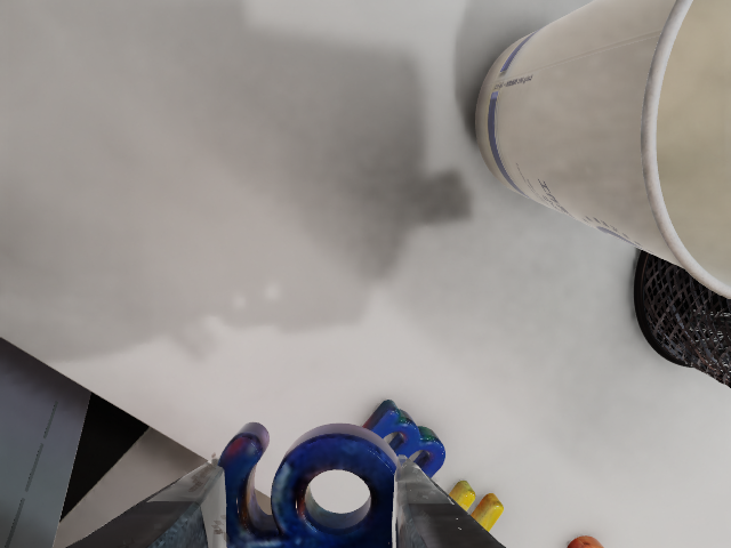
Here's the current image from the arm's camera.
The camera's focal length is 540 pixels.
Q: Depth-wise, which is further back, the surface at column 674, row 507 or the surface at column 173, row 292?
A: the surface at column 674, row 507
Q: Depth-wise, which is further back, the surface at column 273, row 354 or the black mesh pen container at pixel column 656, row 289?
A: the black mesh pen container at pixel column 656, row 289
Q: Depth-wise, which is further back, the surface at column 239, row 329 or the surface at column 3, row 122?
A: the surface at column 239, row 329
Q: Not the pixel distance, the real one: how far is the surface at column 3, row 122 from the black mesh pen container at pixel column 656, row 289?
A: 216 millimeters
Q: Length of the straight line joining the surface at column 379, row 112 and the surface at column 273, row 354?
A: 82 millimeters
